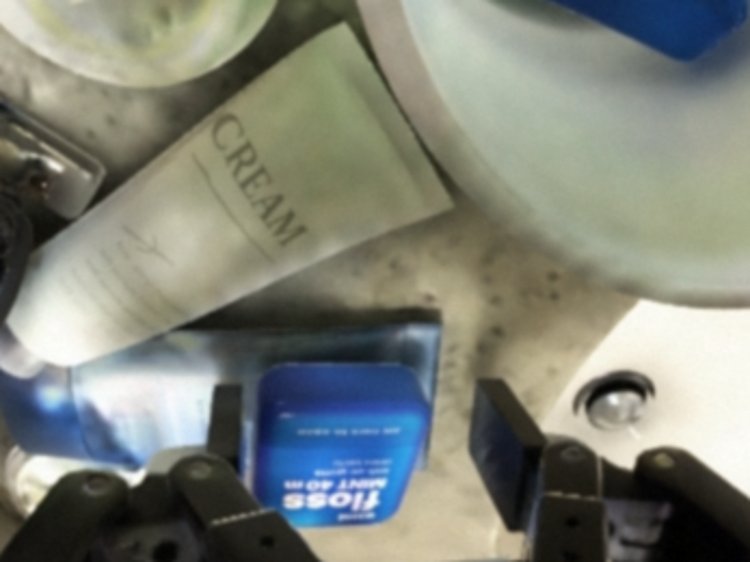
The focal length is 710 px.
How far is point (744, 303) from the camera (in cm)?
6.0
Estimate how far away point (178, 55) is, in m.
0.117
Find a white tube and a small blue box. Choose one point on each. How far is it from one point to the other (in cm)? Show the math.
White tube: pixel (215, 234), depth ≈ 14.1 cm
Small blue box: pixel (349, 457), depth ≈ 16.7 cm
Gap in the image plane ≈ 6.0 cm
Depth gap = 16.7 − 14.1 = 2.6 cm
Straight-line distance = √(gap in the image plane² + depth gap²) = √(6.0² + 2.6²) = 6.5 cm
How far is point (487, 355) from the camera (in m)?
0.182
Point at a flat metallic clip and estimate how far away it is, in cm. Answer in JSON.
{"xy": [42, 154], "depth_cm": 15.2}
